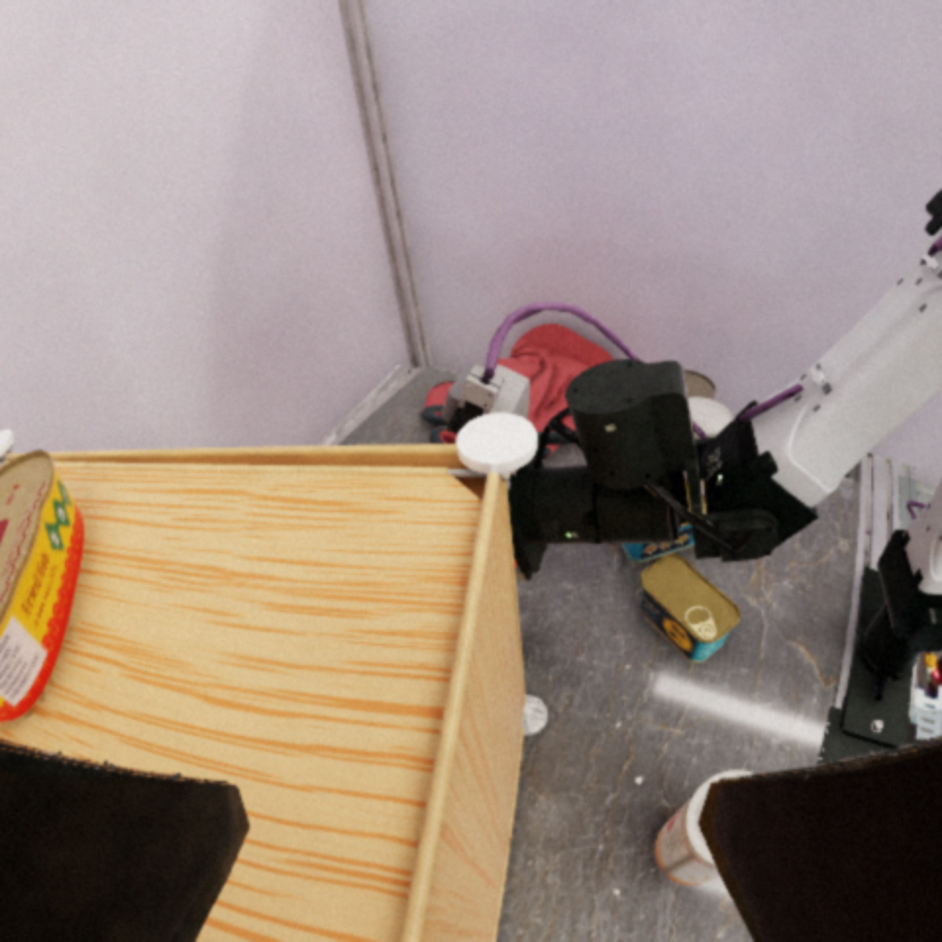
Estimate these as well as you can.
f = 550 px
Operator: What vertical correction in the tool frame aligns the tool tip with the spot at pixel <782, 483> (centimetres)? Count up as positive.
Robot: 1.3
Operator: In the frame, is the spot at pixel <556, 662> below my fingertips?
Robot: no
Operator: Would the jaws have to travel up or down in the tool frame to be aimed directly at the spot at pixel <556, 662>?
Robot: down
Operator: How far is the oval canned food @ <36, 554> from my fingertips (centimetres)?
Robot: 22.2
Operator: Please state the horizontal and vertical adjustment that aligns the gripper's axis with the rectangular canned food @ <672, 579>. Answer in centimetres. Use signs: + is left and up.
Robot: [-19.2, -11.2]
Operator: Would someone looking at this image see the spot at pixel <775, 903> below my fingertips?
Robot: yes
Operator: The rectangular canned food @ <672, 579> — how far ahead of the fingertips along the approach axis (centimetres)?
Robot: 38.9
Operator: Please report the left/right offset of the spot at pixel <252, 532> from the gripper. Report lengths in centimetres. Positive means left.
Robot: 10.0
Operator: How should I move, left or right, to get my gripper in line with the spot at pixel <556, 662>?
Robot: right
